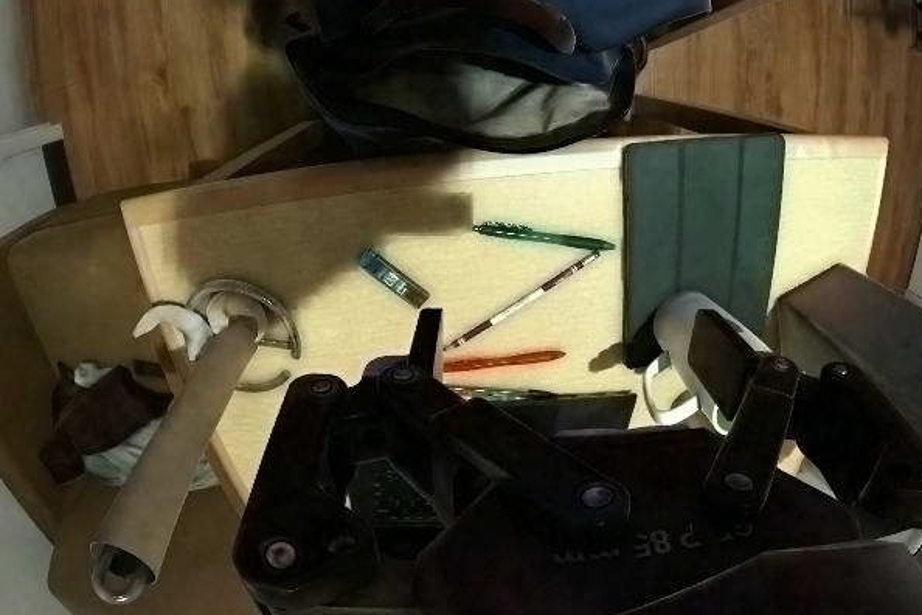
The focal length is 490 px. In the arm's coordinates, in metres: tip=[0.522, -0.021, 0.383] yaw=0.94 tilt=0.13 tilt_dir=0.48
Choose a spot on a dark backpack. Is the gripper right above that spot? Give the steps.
Dark backpack: at (377, 86)
Going straight down, the gripper lands at: (480, 158)
Error right in the image ≈ -0.087 m
Error up in the image ≈ 0.068 m
Image right, in the arm's axes = (cos(yaw), sin(yaw)) = (cos(0.94), sin(0.94)) = (0.590, 0.808)
Image up, in the arm's axes = (-sin(yaw), cos(yaw)) = (-0.808, 0.590)
Move = error right × image right + error up × image up = -0.087 × (0.590, 0.808) + 0.068 × (-0.808, 0.590) = (-0.106, -0.030) m
Goal = tip + move = (0.522, -0.021) + (-0.106, -0.030) = (0.416, -0.051) m
Length of the move = √((-0.106)² + (-0.030)²) = 0.110 m
Lined up (within 0.02 m)? 0.110 ≥ 0.02, so no
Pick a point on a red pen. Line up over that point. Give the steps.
Red pen: at (508, 361)
Going straight down, the gripper lands at: (480, 158)
Error right in the image ≈ 0.032 m
Error up in the image ≈ -0.208 m
Image right, in the arm's axes = (cos(yaw), sin(yaw)) = (cos(0.94), sin(0.94)) = (0.590, 0.808)
Image up, in the arm's axes = (-sin(yaw), cos(yaw)) = (-0.808, 0.590)
Move = error right × image right + error up × image up = 0.032 × (0.590, 0.808) + (-0.208) × (-0.808, 0.590) = (0.187, -0.097) m
Goal = tip + move = (0.522, -0.021) + (0.187, -0.097) = (0.709, -0.118) m
Length of the move = √(0.187² + (-0.097)²) = 0.211 m
Lined up to begin with (within 0.02 m)? 0.211 ≥ 0.02, so no
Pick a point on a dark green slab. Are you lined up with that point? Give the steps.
Dark green slab: at (731, 211)
Going straight down, the gripper lands at: (480, 158)
Error right in the image ≈ 0.263 m
Error up in the image ≈ -0.045 m
Image right, in the arm's axes = (cos(yaw), sin(yaw)) = (cos(0.94), sin(0.94)) = (0.590, 0.808)
Image up, in the arm's axes = (-sin(yaw), cos(yaw)) = (-0.808, 0.590)
Move = error right × image right + error up × image up = 0.263 × (0.590, 0.808) + (-0.045) × (-0.808, 0.590) = (0.192, 0.186) m
Goal = tip + move = (0.522, -0.021) + (0.192, 0.186) = (0.714, 0.165) m
Length of the move = √(0.192² + 0.186²) = 0.267 m
Lined up (within 0.02 m)? 0.267 ≥ 0.02, so no
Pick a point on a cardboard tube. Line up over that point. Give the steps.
Cardboard tube: at (140, 499)
Going straight down, the gripper lands at: (480, 158)
Error right in the image ≈ -0.241 m
Error up in the image ≈ -0.146 m
Image right, in the arm's axes = (cos(yaw), sin(yaw)) = (cos(0.94), sin(0.94)) = (0.590, 0.808)
Image up, in the arm's axes = (-sin(yaw), cos(yaw)) = (-0.808, 0.590)
Move = error right × image right + error up × image up = -0.241 × (0.590, 0.808) + (-0.146) × (-0.808, 0.590) = (-0.024, -0.281) m
Goal = tip + move = (0.522, -0.021) + (-0.024, -0.281) = (0.498, -0.302) m
Length of the move = √((-0.024)² + (-0.281)²) = 0.282 m
Lined up to begin with (within 0.02 m)? 0.282 ≥ 0.02, so no
